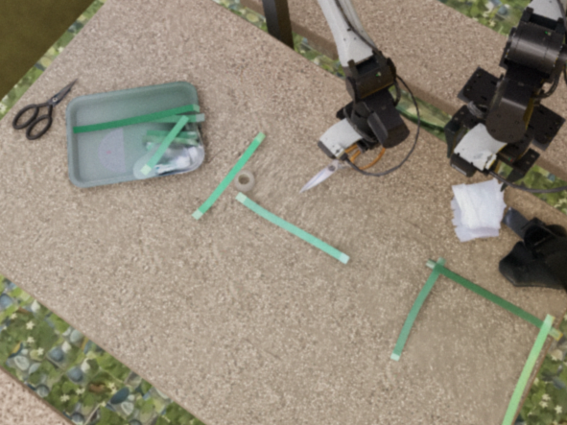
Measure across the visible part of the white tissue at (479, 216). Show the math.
Actual size ≈ 11.2 cm
Edges: (474, 184), (483, 237)
Apparent size = sqrt((483 - 474)^2 + (237 - 184)^2) = 54 px
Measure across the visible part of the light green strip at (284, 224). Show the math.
Actual size ≈ 26.3 cm
Edges: (237, 196), (347, 261)
Apparent size = sqrt((347 - 237)^2 + (261 - 196)^2) = 128 px
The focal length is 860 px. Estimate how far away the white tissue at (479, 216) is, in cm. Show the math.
Depth = focal length * actual size / apparent size = 860 * 11.2 / 54 = 178.4 cm
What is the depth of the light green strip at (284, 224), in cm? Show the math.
Depth = focal length * actual size / apparent size = 860 * 26.3 / 128 = 176.7 cm
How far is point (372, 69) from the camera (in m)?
1.49
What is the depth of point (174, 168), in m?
1.77
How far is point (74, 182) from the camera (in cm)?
175.9
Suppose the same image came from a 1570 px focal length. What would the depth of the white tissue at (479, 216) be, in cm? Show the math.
Depth = focal length * actual size / apparent size = 1570 * 11.2 / 54 = 325.6 cm
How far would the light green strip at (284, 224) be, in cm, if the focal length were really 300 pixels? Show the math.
Depth = focal length * actual size / apparent size = 300 * 26.3 / 128 = 61.6 cm
